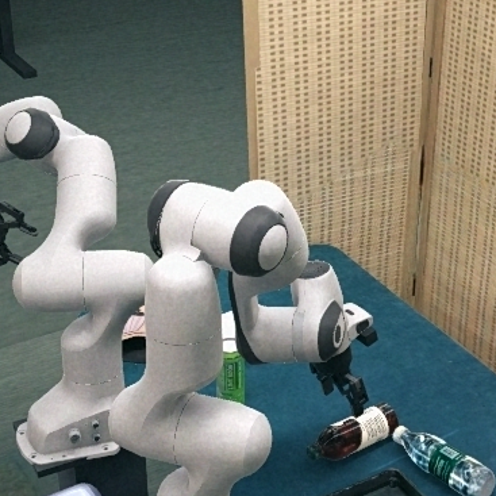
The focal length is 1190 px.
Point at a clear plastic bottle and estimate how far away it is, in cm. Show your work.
Pixel: (445, 460)
Opposite edges: (400, 436), (492, 491)
Size in pixels = √((492 - 400)² + (491 - 436)²) = 107 px
Physical size ≈ 21.2 cm
Distance from the camera = focal length × physical size / size in pixels = 1190 × 21.2 / 107 = 235.8 cm
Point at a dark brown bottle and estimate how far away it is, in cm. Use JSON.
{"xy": [331, 438], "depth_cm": 225.5}
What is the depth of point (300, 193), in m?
2.979
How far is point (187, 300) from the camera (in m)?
1.646
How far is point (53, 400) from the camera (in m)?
2.254
